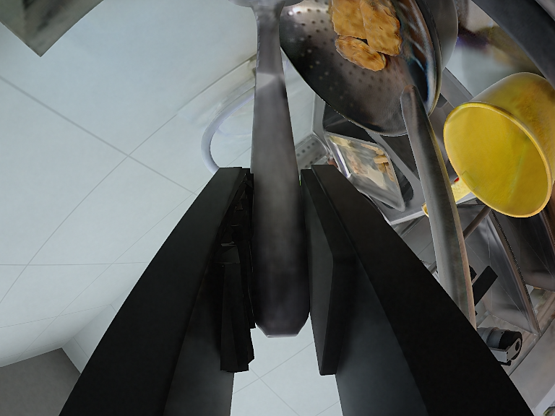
Input: Could you tell me how far apart the fried fritter near (379,14) and the white tap near (230,109) really are?
Output: 40.3 cm
Input: How far from the camera would you say the fried fritter near (379,14) is?
Output: 24.2 cm
Input: How much farther off is the point at (334,120) than the white tap near (230,109)?
Output: 43.5 cm
Input: nearer the camera? the point at (48,273) or the point at (131,27)
Output: The point at (131,27)
Input: Give me the depth of the point at (16,122).
Output: 27.3 cm
Input: Using depth, how far is the point at (131,27) from the point at (29,85)?
Output: 15.9 cm
